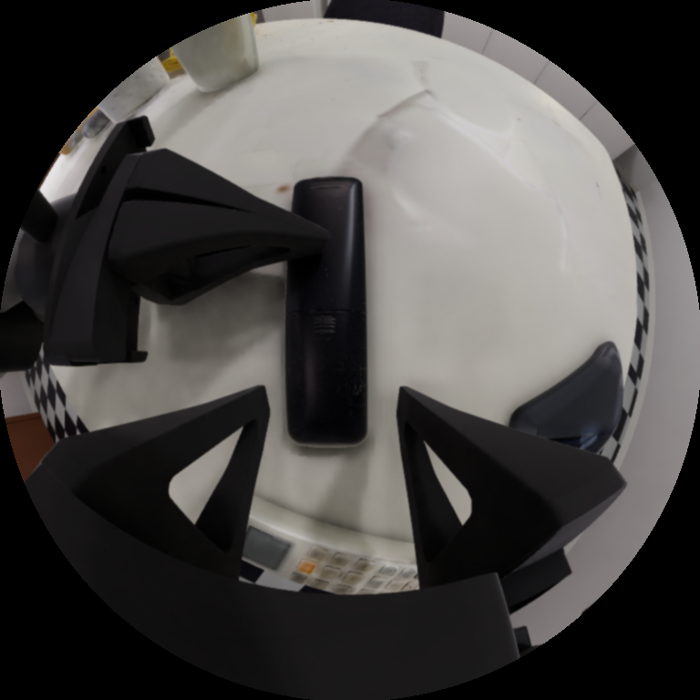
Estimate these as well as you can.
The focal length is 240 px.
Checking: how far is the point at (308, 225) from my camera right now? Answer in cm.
8.2

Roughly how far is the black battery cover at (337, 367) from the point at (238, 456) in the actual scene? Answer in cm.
5.2

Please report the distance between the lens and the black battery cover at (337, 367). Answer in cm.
9.8

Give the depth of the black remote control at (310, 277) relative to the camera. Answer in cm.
10.1

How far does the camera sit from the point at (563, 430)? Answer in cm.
9.9

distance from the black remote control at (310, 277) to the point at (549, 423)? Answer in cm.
14.8

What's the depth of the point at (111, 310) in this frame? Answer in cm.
4.7

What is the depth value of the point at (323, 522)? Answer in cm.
11.2

